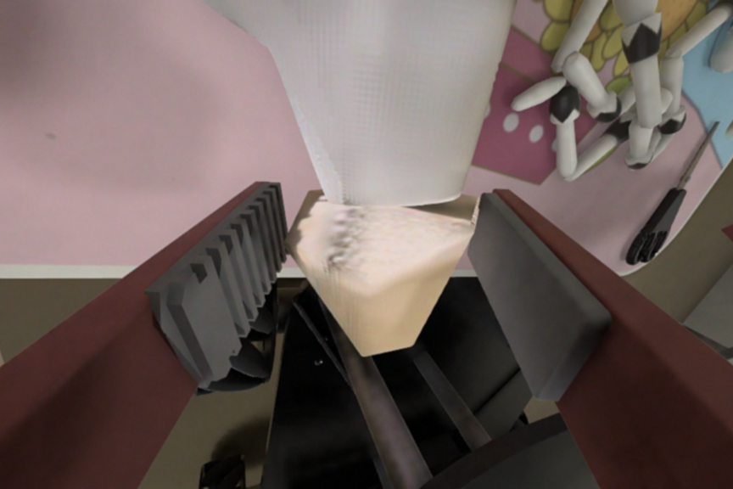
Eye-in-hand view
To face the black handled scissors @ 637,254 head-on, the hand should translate 26.0 cm to the right and 12.0 cm down.
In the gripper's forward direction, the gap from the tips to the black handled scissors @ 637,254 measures 17.8 cm.
